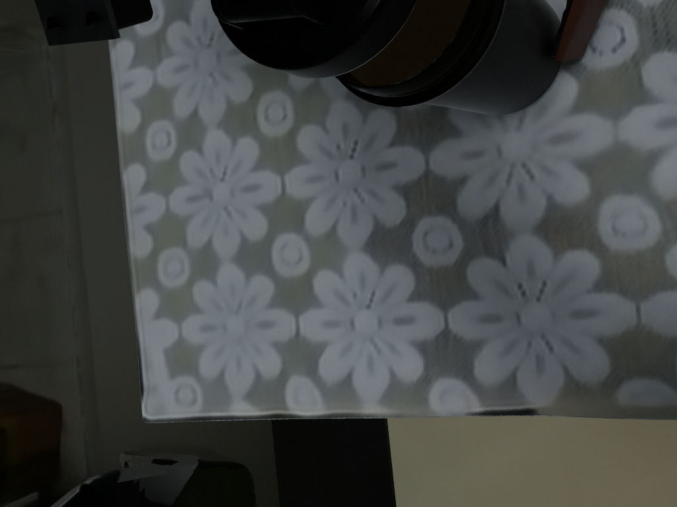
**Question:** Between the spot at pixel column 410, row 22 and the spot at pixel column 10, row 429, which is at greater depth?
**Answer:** the spot at pixel column 10, row 429

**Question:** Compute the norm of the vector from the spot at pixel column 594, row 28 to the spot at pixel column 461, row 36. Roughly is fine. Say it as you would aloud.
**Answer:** thirteen centimetres

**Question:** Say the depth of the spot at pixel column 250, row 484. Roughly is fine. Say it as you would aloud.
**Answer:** one hundred twenty-five centimetres

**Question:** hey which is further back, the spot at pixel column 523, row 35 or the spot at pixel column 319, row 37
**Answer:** the spot at pixel column 523, row 35

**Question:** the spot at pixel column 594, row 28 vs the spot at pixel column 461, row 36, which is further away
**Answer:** the spot at pixel column 594, row 28

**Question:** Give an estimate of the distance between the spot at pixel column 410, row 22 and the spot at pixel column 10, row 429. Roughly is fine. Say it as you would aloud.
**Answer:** one hundred twenty-eight centimetres

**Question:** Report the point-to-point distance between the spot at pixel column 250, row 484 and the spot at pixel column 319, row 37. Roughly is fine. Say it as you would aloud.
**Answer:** one hundred seven centimetres

